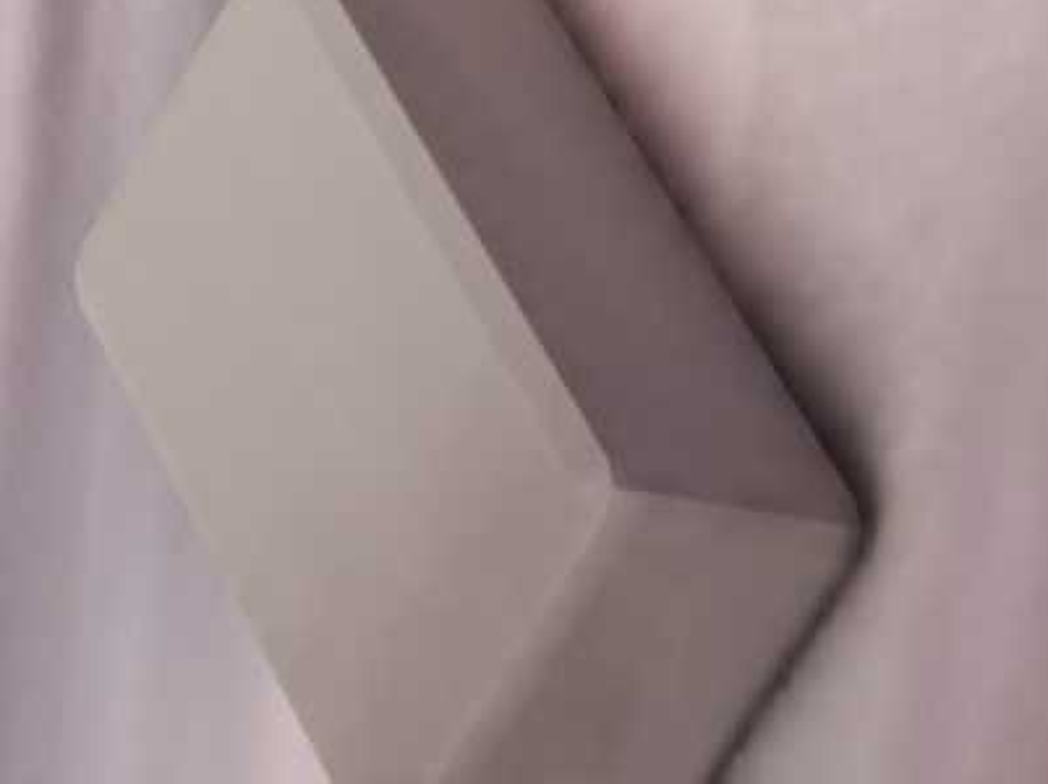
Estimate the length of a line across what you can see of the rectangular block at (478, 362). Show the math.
Physical span ≈ 5.9 cm
Edges: (201, 534), (689, 232)
Apparent span = √((689 - 201)² + (534 - 232)²) = 574 px
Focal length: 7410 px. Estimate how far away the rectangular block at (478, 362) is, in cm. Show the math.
Depth = focal length · physical span / apparent span = 7410 · 5.9 / 574 = 76.2 cm
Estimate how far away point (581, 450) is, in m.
0.706
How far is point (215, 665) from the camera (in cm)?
80.5
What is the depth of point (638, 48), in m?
0.766
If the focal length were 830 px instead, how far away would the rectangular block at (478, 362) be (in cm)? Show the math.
Depth = focal length · physical span / apparent span = 830 · 5.9 / 574 = 8.5 cm
